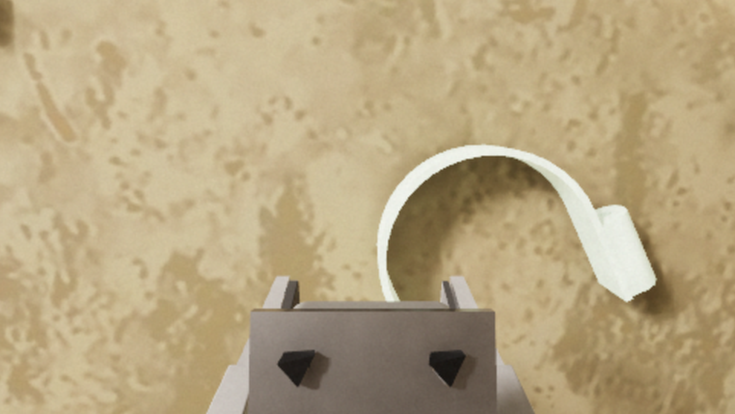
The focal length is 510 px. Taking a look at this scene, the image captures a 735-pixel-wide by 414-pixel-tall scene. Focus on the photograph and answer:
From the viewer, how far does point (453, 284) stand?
0.155 meters

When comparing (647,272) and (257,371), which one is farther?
(647,272)

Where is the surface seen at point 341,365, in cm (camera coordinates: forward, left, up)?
(5.7, 0.3, -1.7)

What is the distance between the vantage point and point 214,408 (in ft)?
0.341

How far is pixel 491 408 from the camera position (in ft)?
0.185

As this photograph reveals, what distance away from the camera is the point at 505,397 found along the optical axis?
0.350ft

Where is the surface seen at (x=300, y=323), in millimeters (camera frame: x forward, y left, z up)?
(57, 7, -13)

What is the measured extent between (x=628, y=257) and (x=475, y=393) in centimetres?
18.3

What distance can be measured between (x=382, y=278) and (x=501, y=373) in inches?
3.96

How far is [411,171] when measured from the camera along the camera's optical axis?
0.742ft

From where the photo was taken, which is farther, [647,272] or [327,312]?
[647,272]

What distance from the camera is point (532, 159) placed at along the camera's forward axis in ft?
0.665

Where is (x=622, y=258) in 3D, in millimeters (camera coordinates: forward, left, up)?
(212, -106, -21)

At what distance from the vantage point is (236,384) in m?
0.110

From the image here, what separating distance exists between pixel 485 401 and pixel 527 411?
0.178ft

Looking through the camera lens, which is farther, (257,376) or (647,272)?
(647,272)

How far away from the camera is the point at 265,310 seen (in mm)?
57

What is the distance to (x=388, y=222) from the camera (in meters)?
0.207

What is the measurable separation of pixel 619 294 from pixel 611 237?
0.026 m
